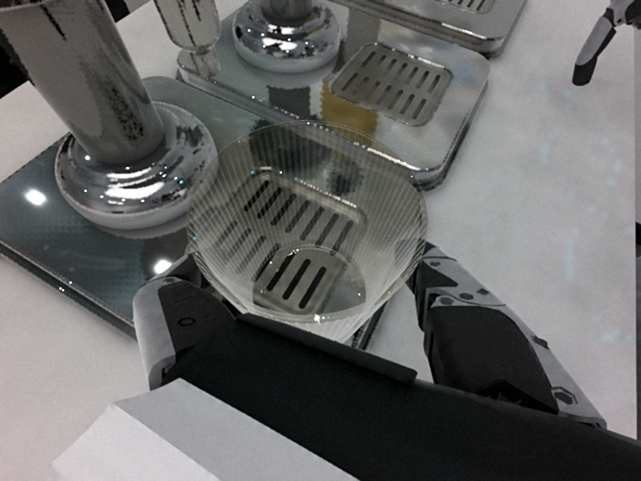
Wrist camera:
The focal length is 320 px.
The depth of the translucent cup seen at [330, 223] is 0.194 m.
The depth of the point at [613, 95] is 0.376 m.
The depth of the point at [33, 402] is 0.198 m.
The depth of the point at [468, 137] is 0.330 m.
